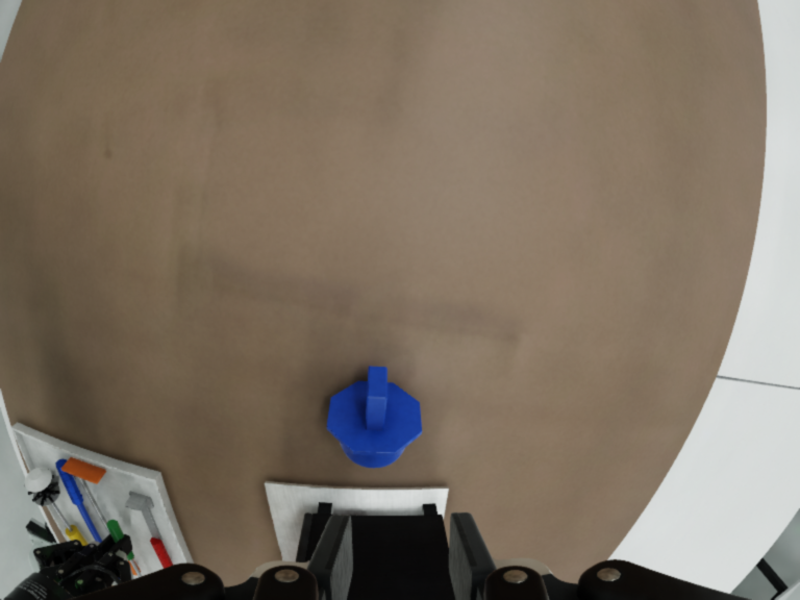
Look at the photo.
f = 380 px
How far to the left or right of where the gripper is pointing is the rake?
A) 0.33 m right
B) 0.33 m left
B
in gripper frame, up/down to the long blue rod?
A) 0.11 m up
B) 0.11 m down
B
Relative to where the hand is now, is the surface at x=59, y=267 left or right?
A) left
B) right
A
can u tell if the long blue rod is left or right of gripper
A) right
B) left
B
